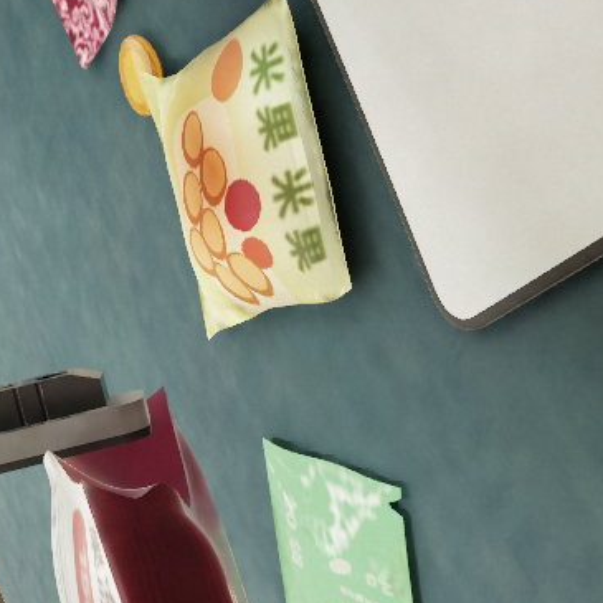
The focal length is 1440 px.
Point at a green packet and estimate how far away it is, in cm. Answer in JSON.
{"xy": [316, 527], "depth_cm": 51.6}
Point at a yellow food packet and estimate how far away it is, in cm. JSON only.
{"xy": [266, 164], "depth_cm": 43.8}
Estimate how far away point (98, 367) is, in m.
0.680
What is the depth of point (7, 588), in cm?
95.9
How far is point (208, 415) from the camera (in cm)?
58.4
